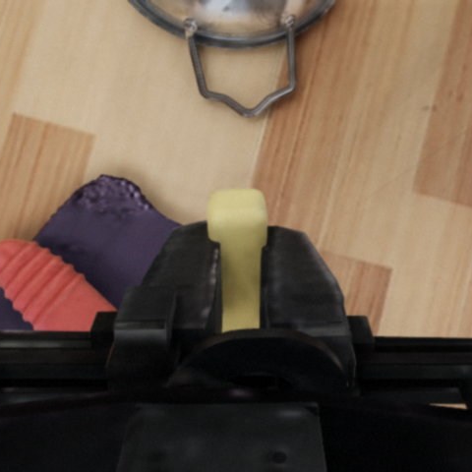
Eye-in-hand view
Please report the up or down distance, in the wrist camera image, between the gripper's pointing line and the silver vessel. Measure in cm. -> 4.4 cm up in the tool frame.
Give the along-axis distance from the fingertip plane to the silver vessel. Measure in cm. -> 10.7 cm or so.
Can you see if the silver vessel is left of the fingertips? -> Nope
